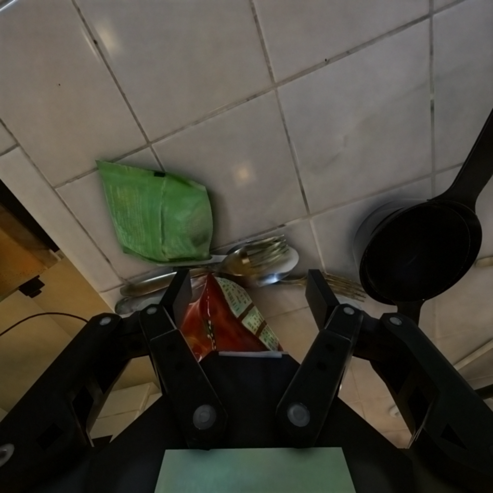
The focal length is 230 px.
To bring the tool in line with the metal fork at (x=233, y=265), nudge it left.
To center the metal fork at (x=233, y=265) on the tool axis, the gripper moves 14 mm to the left and 18 mm down.
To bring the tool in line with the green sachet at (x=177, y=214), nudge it left.
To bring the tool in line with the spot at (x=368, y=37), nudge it right.
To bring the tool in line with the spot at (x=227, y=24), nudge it left.
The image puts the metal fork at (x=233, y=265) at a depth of 207 mm.
